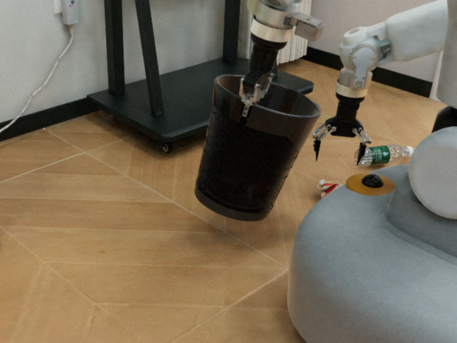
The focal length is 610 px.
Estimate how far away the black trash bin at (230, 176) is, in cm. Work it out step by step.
Physical size: about 19.2 cm
Opposite edges: (202, 153), (281, 187)
Size in pixels = sqrt((281 - 202)^2 + (187 - 153)^2) = 86 px
Distance from the camera = focal length * physical size / size in pixels = 610 * 19.2 / 86 = 136.2 cm
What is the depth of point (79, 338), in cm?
121.3
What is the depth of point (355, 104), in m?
1.479
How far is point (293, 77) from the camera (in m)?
2.223
